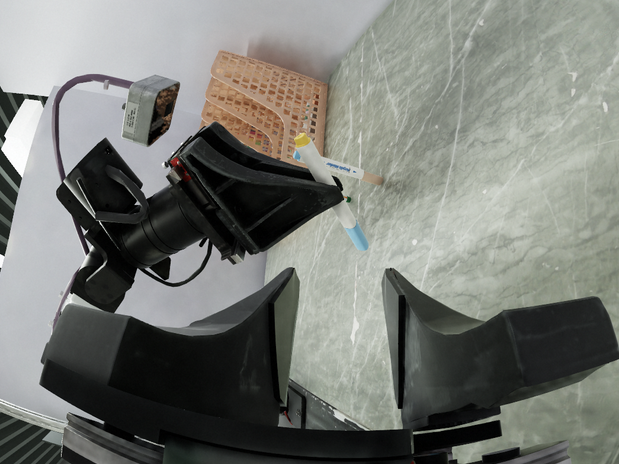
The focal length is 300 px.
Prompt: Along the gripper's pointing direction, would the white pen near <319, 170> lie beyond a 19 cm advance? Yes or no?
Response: no

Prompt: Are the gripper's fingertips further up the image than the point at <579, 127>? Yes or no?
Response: No.

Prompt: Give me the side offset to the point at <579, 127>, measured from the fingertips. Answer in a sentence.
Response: It comes to 17.6 cm to the right.

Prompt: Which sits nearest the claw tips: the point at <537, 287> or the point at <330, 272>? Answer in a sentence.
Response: The point at <537, 287> is closer.

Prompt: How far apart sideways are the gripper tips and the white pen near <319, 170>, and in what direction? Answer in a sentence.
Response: That's 1.6 cm to the left.

